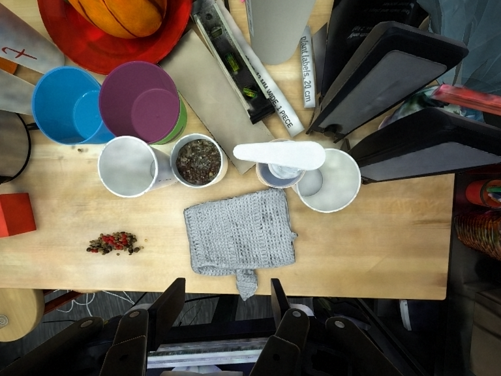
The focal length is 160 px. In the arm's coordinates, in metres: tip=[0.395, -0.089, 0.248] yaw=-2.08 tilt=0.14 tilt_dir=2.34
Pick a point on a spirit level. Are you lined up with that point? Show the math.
Spirit level: at (237, 61)
Where the gripper would land: (244, 227)
Gap right in the picture ≈ -0.011 m
Gap up in the picture ≈ 0.281 m
Picture right, in the arm's axes = (cos(yaw), sin(yaw)) = (cos(-2.08), sin(-2.08)) = (-0.487, -0.873)
Picture up, in the arm's axes = (-sin(yaw), cos(yaw)) = (0.873, -0.487)
Move = gap right * picture right + gap up * picture up = -0.011 * (-0.487, -0.873) + 0.281 * (0.873, -0.487) = (0.251, -0.127) m
New position = tip + move = (0.395, -0.089) + (0.251, -0.127) = (0.646, -0.216) m
Length of the move = sqrt(0.251^2 + (-0.127)^2) = 0.281 m
Lined up (within 0.02 m)? 0.281 >= 0.02, so no
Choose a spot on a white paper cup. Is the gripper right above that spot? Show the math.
White paper cup: at (122, 167)
Where the gripper would land: (244, 227)
Gap right in the picture ≈ -0.177 m
Gap up in the picture ≈ 0.104 m
Picture right, in the arm's axes = (cos(yaw), sin(yaw)) = (cos(-2.08), sin(-2.08)) = (-0.487, -0.873)
Picture up, in the arm's axes = (-sin(yaw), cos(yaw)) = (0.873, -0.487)
Move = gap right * picture right + gap up * picture up = -0.177 * (-0.487, -0.873) + 0.104 * (0.873, -0.487) = (0.177, 0.104) m
New position = tip + move = (0.395, -0.089) + (0.177, 0.104) = (0.572, 0.015) m
Length of the move = sqrt(0.177^2 + 0.104^2) = 0.205 m
Lined up (within 0.02 m)? 0.205 >= 0.02, so no
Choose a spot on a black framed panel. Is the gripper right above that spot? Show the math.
Black framed panel: at (381, 158)
Where the gripper would land: (244, 227)
Gap right in the picture ≈ 0.161 m
Gap up in the picture ≈ 0.110 m
Picture right, in the arm's axes = (cos(yaw), sin(yaw)) = (cos(-2.08), sin(-2.08)) = (-0.487, -0.873)
Picture up, in the arm's axes = (-sin(yaw), cos(yaw)) = (0.873, -0.487)
Move = gap right * picture right + gap up * picture up = 0.161 * (-0.487, -0.873) + 0.110 * (0.873, -0.487) = (0.018, -0.194) m
New position = tip + move = (0.395, -0.089) + (0.018, -0.194) = (0.413, -0.283) m
Length of the move = sqrt(0.018^2 + (-0.194)^2) = 0.195 m
Lined up (within 0.02 m)? 0.195 >= 0.02, so no
